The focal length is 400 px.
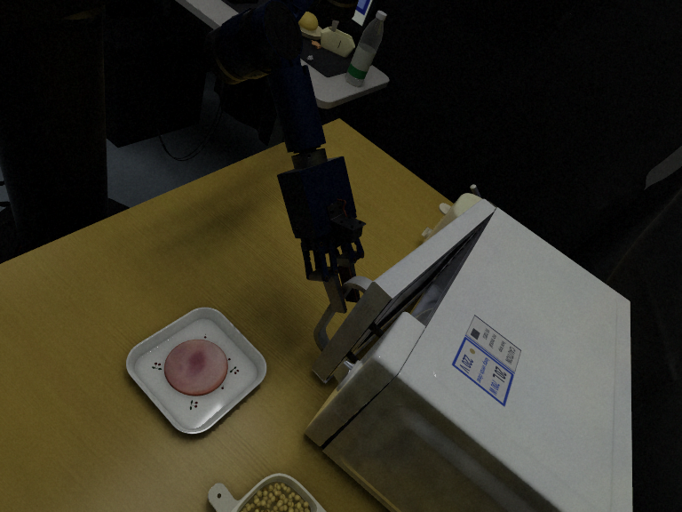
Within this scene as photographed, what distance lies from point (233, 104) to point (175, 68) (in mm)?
481

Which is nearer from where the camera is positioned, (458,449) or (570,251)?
(458,449)

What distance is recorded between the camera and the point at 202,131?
2.050 m

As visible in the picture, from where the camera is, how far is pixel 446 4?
133.5cm

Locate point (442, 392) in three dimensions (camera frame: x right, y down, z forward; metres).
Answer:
(0.101, 0.136, 0.397)

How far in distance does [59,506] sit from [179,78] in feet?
5.771

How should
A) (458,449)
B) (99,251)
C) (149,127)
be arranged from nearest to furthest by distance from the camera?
(458,449), (99,251), (149,127)

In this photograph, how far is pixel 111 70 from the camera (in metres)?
1.518

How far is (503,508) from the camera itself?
1.297 ft

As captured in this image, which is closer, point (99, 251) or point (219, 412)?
point (219, 412)

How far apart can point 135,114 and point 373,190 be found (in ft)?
4.102

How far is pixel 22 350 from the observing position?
50.6 centimetres

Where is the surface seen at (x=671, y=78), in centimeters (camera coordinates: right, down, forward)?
(81.6, -43.7, 98.4)

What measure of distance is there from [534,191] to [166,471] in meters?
1.235

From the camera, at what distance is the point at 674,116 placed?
999 mm

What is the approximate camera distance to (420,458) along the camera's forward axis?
1.399 ft

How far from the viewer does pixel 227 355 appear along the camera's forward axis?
0.600 meters
